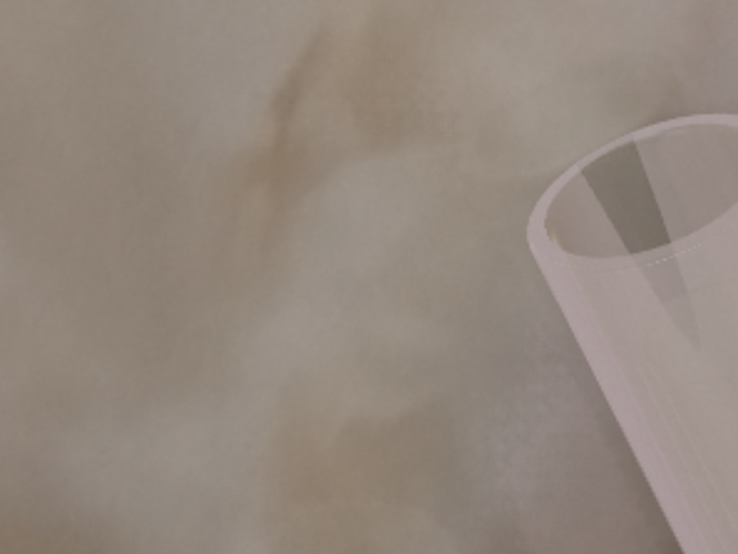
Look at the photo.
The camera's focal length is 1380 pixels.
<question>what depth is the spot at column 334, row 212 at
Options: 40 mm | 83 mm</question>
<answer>83 mm</answer>
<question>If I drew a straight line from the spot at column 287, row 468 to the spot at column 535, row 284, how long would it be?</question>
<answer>20 mm.</answer>
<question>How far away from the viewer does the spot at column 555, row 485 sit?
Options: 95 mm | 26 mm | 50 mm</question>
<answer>95 mm</answer>
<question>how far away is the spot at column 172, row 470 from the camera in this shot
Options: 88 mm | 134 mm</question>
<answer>88 mm</answer>
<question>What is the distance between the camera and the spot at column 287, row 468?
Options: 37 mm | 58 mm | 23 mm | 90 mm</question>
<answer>90 mm</answer>
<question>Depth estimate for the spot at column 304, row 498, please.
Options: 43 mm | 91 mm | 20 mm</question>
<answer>91 mm</answer>
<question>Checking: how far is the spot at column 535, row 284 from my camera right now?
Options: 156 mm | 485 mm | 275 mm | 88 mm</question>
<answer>88 mm</answer>
